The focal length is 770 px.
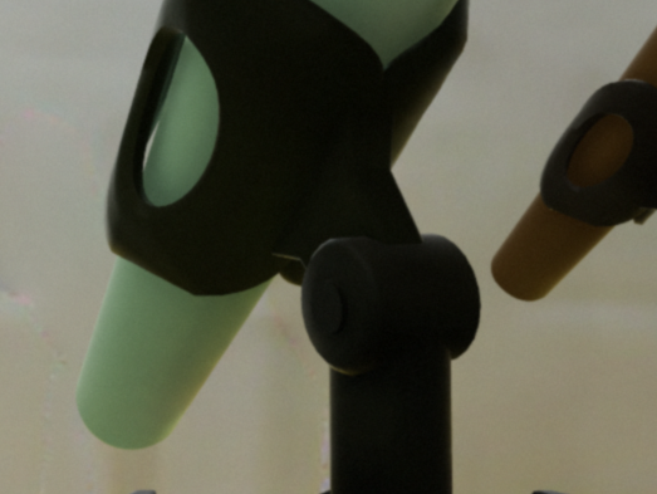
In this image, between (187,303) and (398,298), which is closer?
(398,298)

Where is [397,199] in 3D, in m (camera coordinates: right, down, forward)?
(0.008, -0.006, 0.091)

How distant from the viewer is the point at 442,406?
88 millimetres

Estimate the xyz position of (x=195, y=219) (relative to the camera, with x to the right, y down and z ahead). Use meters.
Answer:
(-0.018, -0.004, 0.101)

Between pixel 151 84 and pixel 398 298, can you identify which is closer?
pixel 398 298

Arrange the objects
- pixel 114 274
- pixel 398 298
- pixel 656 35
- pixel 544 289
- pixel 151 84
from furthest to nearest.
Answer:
pixel 544 289, pixel 656 35, pixel 114 274, pixel 151 84, pixel 398 298

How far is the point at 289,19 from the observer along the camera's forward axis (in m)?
0.081

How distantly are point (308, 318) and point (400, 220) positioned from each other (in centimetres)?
1.5

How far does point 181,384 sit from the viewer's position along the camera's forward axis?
14.2 cm

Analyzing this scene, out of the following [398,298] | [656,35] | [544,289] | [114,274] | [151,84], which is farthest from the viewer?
[544,289]

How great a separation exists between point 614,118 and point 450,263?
0.593 feet

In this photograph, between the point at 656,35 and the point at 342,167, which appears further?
the point at 656,35

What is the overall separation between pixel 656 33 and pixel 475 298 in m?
0.178

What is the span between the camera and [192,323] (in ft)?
0.414

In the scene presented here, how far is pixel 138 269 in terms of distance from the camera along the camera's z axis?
0.402 feet

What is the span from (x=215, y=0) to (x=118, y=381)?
0.083 meters

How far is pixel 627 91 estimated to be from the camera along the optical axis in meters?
0.238

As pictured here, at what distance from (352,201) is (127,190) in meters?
0.037

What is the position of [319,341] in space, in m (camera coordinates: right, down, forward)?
(-0.001, 0.011, 0.089)

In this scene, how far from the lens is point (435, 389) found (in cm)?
8.7

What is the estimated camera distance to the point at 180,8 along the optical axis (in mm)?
88

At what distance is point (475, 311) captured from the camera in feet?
0.289
